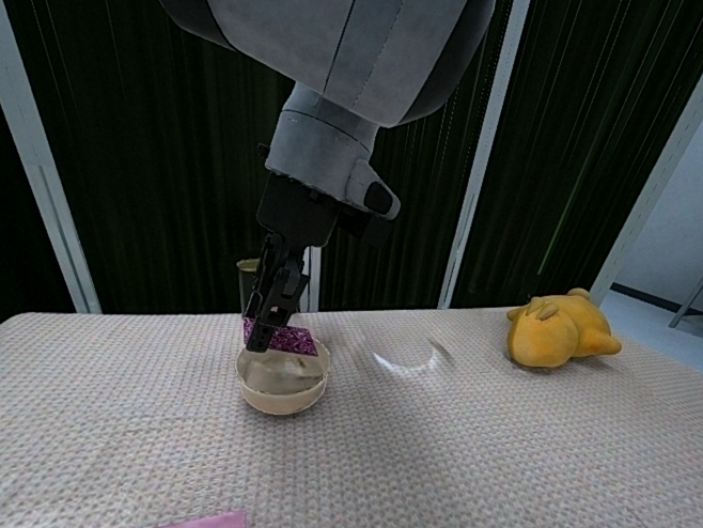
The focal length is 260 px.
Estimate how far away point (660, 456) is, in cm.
30.7
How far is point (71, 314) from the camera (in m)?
0.488
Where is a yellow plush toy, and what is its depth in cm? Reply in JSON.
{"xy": [550, 343], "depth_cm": 39.7}
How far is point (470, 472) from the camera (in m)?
0.274
